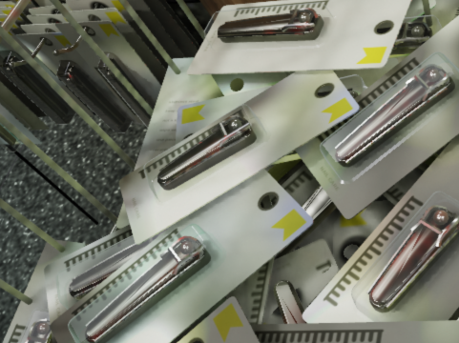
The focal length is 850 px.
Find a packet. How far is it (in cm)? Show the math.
Location: (203, 177)
Endpoints: (127, 213), (341, 82)
Apparent span = √((341 - 127)² + (213 - 82)²) = 251 px
Physical span ≈ 12.1 cm
Depth = focal length × physical span / apparent span = 850 × 12.1 / 251 = 41.0 cm
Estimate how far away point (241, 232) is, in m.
0.38
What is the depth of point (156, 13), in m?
0.65
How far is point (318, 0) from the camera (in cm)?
45.0
